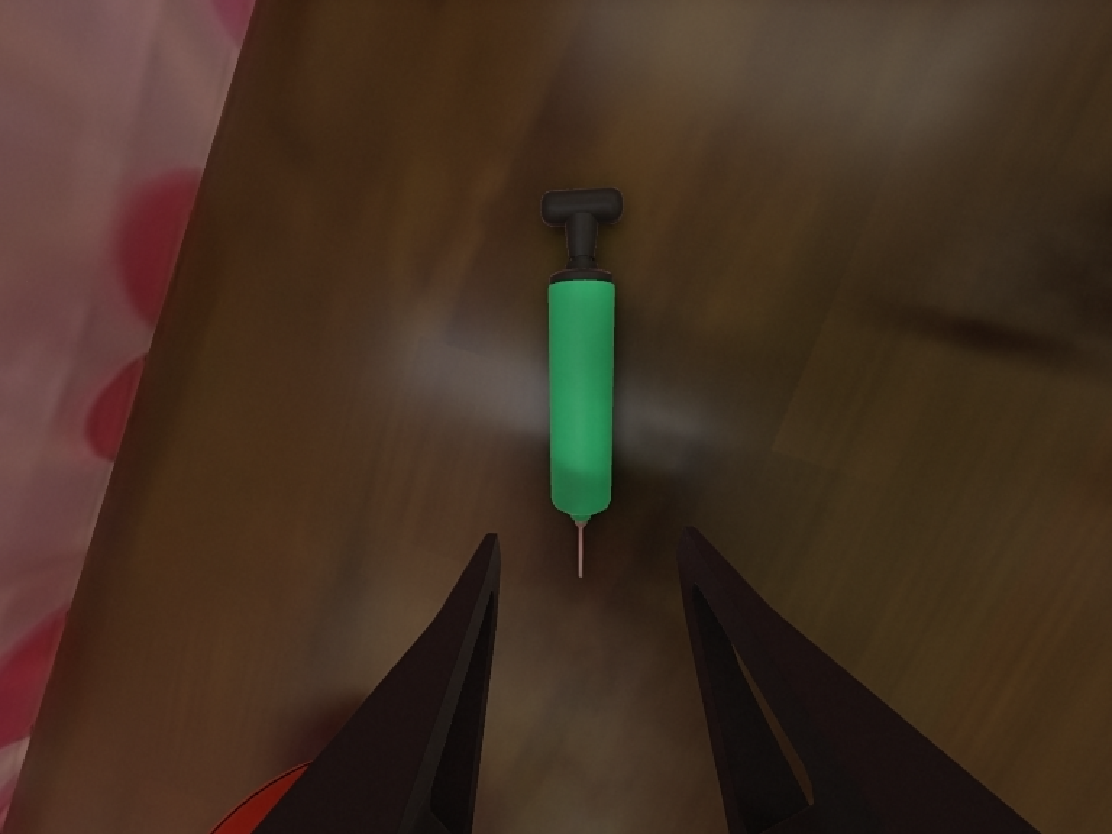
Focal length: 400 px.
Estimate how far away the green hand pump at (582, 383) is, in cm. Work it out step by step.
True size ≈ 17.6 cm
Edges: (582, 188), (582, 575)
Size in the image = 575 - 188 = 387 px
Distance = focal length × true size / size in the image = 400 × 17.6 / 387 = 18.2 cm
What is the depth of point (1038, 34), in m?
0.161
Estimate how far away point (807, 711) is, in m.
0.061
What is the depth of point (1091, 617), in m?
0.188
